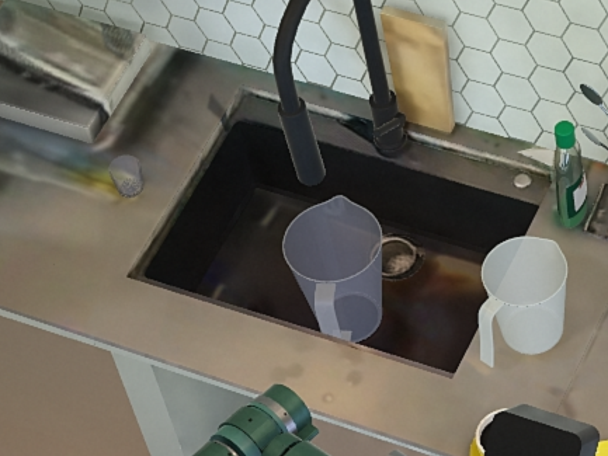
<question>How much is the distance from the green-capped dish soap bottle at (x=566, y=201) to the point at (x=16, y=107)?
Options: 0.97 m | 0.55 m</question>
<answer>0.97 m</answer>
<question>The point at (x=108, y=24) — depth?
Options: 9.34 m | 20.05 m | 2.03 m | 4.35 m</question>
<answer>4.35 m</answer>
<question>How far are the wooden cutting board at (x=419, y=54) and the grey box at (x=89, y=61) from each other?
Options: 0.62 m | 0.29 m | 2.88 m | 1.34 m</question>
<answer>0.62 m</answer>
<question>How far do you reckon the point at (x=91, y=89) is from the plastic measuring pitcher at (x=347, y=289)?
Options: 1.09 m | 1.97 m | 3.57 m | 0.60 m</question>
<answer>0.60 m</answer>
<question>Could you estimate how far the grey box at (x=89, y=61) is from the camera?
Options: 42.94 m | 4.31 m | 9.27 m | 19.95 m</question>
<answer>4.31 m</answer>
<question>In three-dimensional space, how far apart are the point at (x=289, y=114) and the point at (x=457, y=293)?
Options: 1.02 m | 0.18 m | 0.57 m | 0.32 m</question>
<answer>0.57 m</answer>
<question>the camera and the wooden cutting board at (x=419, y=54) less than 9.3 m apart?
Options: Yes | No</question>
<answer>Yes</answer>
